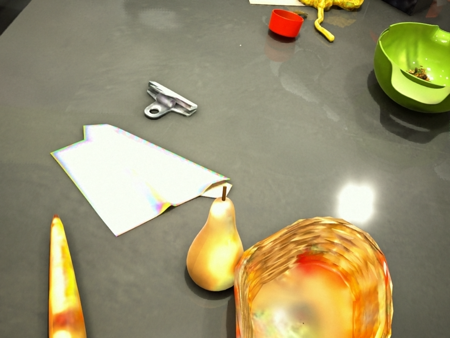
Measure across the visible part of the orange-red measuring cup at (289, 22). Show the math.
True size ≈ 6.0 cm
Opposite edges: (270, 18), (301, 25)
Size in pixels = √((301 - 270)² + (25 - 18)²) = 32 px
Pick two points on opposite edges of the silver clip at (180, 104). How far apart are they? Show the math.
True size ≈ 6.9 cm
Opposite edges: (154, 100), (197, 107)
Size in pixels = √((197 - 154)² + (107 - 100)²) = 44 px
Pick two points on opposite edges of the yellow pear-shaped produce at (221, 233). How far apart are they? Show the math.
True size ≈ 10.3 cm
Opposite edges: (204, 288), (232, 201)
Size in pixels = √((232 - 204)² + (288 - 201)²) = 91 px
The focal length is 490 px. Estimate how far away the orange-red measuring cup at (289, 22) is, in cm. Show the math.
Distance from the camera = focal length × true size / size in pixels = 490 × 6.0 / 32 = 91.9 cm
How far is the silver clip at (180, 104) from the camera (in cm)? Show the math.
Distance from the camera = focal length × true size / size in pixels = 490 × 6.9 / 44 = 76.8 cm
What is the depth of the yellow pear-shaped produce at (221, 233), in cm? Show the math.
Distance from the camera = focal length × true size / size in pixels = 490 × 10.3 / 91 = 55.5 cm
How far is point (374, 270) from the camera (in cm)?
56.7
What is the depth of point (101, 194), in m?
0.635
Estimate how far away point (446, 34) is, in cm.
90.3
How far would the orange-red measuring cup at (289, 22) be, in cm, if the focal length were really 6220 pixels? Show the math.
Distance from the camera = focal length × true size / size in pixels = 6220 × 6.0 / 32 = 1166.2 cm
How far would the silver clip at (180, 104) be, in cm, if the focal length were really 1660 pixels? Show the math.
Distance from the camera = focal length × true size / size in pixels = 1660 × 6.9 / 44 = 260.3 cm
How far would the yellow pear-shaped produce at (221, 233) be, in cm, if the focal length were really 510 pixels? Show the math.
Distance from the camera = focal length × true size / size in pixels = 510 × 10.3 / 91 = 57.7 cm
